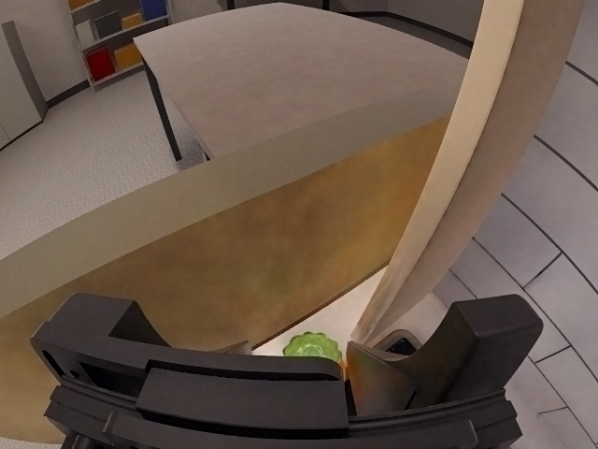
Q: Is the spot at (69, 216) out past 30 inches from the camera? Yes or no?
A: yes
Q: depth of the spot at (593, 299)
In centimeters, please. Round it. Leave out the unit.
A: 8
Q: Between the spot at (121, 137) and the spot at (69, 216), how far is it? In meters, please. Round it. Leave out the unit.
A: 0.69
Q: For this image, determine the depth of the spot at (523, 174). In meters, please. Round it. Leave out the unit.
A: 0.10
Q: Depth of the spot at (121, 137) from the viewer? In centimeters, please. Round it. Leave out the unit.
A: 160
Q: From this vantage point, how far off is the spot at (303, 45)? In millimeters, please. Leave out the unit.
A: 578
